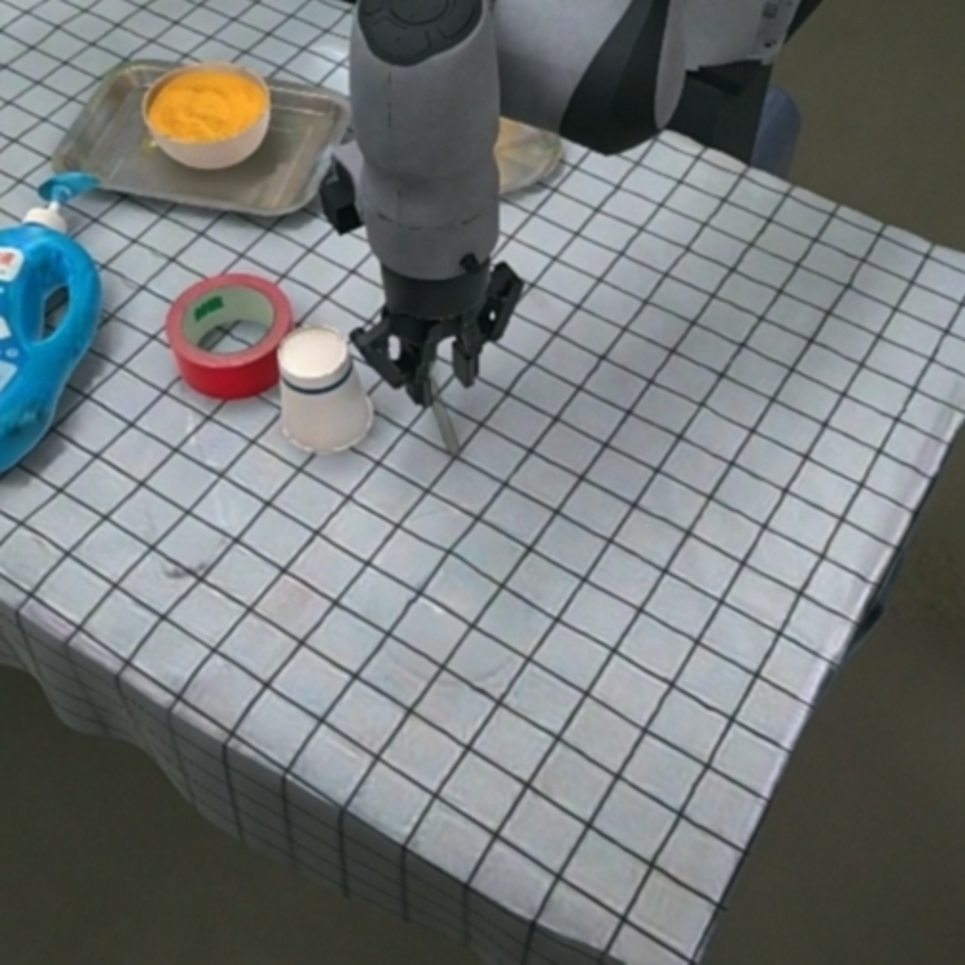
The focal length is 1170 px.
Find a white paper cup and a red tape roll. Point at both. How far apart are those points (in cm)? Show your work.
White paper cup: pixel (328, 403), depth ≈ 87.5 cm
Red tape roll: pixel (211, 309), depth ≈ 97.0 cm
Difference across the image ≈ 13.8 cm
Depth difference = 97.0 - 87.5 = 9.5 cm
Straight-line distance = √(difference across the image² + depth difference²) = √(13.8² + 9.5²) = 16.8 cm
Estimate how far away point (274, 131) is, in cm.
113.1
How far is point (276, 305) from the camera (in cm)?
94.7
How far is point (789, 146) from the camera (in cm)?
174.3
